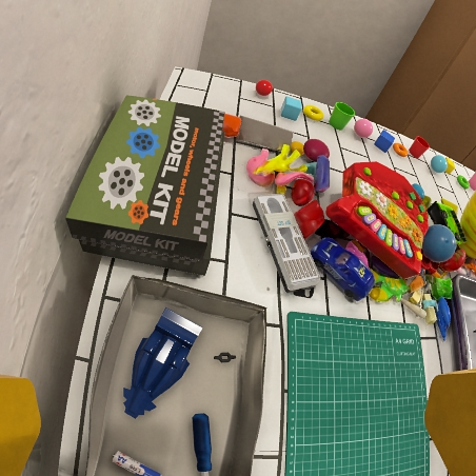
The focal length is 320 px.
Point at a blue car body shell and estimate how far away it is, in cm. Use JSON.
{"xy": [154, 369], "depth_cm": 29.2}
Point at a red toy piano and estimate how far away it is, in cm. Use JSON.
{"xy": [381, 193], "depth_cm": 41.9}
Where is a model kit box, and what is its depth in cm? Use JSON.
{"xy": [171, 180], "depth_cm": 33.7}
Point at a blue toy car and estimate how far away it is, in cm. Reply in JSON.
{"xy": [353, 286], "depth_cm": 38.6}
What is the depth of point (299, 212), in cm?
42.1
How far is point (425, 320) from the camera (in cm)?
41.2
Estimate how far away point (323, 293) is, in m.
0.402
